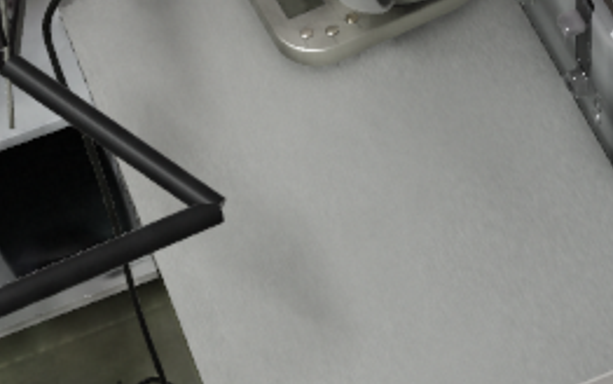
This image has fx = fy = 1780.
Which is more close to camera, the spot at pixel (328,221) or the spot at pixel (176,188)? The spot at pixel (176,188)
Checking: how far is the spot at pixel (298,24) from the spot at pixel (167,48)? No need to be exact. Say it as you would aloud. Thirteen centimetres
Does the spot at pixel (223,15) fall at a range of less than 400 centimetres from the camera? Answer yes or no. Yes
